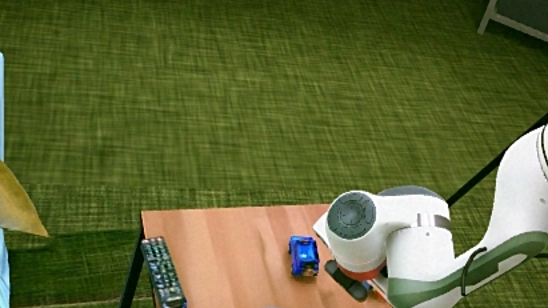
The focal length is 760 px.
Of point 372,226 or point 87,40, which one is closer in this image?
point 372,226

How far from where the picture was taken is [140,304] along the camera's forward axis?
1967 millimetres

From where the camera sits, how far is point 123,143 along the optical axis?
95.22 inches

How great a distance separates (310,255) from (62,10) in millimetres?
1830

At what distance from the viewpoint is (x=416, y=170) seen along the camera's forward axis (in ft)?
8.557

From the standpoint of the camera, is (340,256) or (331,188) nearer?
(340,256)

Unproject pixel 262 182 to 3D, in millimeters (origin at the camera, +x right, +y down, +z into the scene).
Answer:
(-36, 87, 2405)

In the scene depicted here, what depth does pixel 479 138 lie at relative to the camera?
2837 mm

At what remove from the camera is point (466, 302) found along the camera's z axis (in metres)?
2.178

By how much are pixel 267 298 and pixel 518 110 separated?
6.382ft

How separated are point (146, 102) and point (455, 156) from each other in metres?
1.101

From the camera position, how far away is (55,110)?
8.126 feet

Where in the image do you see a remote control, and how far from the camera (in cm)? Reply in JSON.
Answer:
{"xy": [160, 255], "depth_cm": 145.9}

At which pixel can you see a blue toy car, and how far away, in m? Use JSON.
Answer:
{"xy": [307, 248], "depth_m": 1.498}

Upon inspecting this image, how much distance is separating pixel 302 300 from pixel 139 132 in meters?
1.168

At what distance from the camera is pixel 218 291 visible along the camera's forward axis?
1.445 meters

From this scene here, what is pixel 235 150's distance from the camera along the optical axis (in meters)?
2.499

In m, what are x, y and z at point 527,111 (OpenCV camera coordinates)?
(1.045, -0.175, 3.060)
